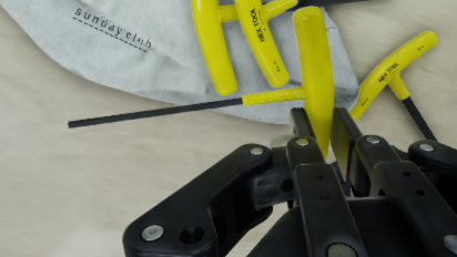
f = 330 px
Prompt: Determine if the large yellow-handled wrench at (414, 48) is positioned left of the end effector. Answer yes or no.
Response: no

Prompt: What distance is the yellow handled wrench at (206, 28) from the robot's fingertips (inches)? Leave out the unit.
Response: 5.1

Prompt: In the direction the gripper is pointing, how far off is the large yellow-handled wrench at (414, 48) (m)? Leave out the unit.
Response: 0.179

